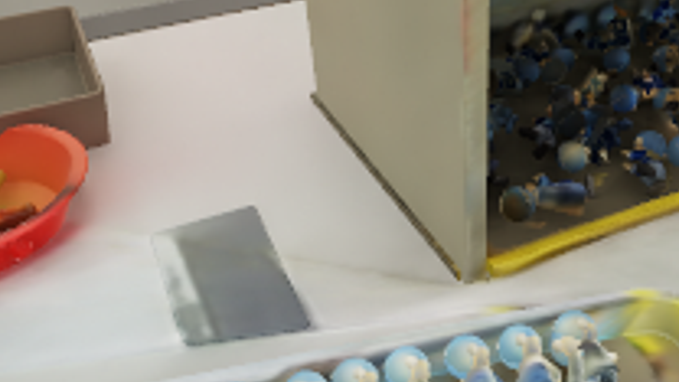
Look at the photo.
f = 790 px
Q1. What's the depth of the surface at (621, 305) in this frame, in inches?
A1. Approximately 17.2 in

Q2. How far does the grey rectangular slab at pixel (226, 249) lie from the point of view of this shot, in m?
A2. Approximately 0.553 m

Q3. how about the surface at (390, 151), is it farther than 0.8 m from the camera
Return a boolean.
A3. False

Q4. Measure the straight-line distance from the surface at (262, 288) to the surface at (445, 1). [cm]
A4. Approximately 21.7 cm

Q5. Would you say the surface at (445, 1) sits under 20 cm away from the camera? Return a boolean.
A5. False

